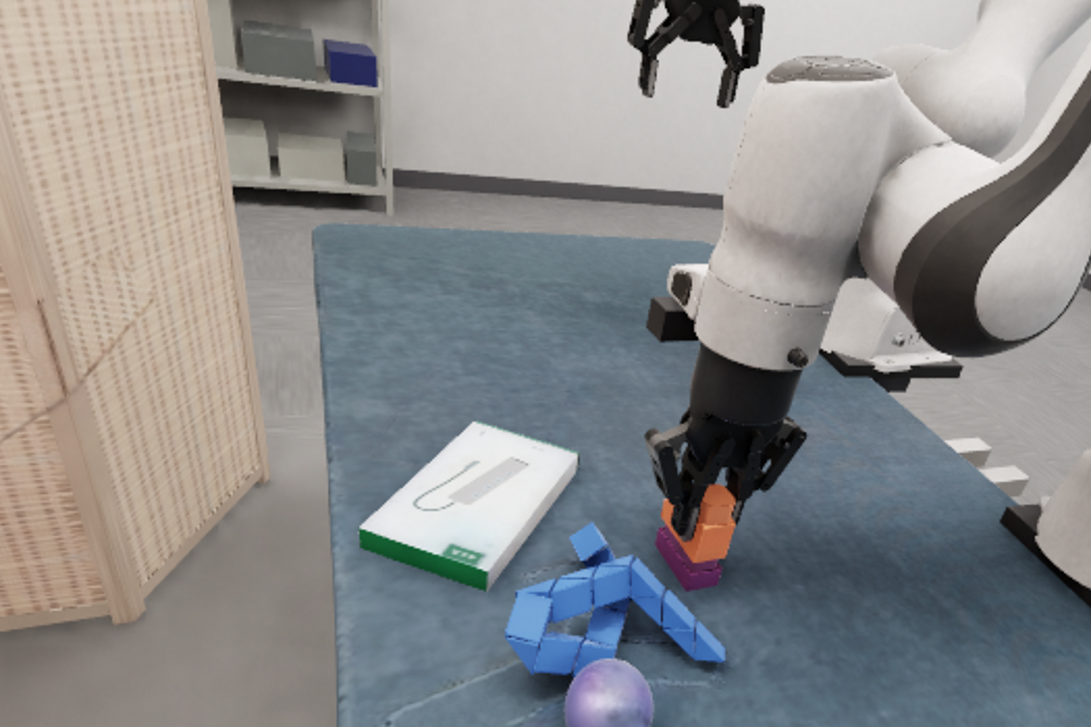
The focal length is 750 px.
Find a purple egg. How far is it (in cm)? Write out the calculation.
Position in the image: (624, 696)
Opposite edges: (565, 709), (652, 709)
Apparent size = 652 - 565 = 87 px
Actual size ≈ 5.4 cm
Depth = focal length * actual size / apparent size = 750 * 5.4 / 87 = 46.6 cm
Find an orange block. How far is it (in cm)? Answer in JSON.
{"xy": [709, 528], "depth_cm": 59.7}
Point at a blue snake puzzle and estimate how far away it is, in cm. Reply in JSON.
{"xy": [624, 576], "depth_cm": 54.7}
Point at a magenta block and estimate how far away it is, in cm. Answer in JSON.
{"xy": [688, 578], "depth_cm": 62.4}
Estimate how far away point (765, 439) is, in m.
0.578
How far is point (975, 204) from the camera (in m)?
0.388
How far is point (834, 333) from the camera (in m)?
1.077
